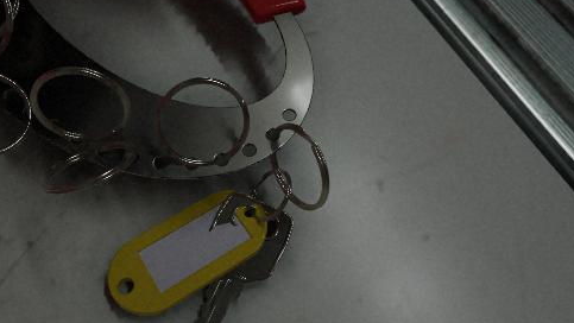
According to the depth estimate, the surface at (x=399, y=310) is 14.3 centimetres from the camera.
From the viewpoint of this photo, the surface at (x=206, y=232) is 14.2 centimetres away.
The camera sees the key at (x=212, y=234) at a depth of 14.1 centimetres.
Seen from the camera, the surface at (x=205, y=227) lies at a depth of 14.2 centimetres.
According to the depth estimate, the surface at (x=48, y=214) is 14.3 centimetres from the camera.
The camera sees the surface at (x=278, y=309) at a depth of 13.9 centimetres.
